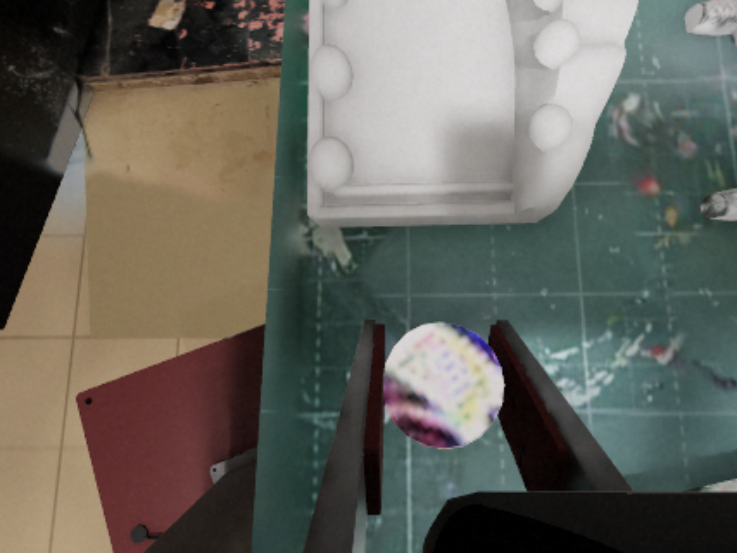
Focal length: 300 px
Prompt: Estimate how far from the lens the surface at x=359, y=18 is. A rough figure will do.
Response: 0.13 m

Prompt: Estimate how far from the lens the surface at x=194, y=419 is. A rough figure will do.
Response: 0.57 m

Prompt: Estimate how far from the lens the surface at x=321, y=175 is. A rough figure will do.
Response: 0.12 m

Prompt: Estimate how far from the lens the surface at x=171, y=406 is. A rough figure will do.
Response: 0.58 m

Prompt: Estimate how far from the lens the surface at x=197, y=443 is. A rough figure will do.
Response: 0.57 m

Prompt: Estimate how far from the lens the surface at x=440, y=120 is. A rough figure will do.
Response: 0.12 m

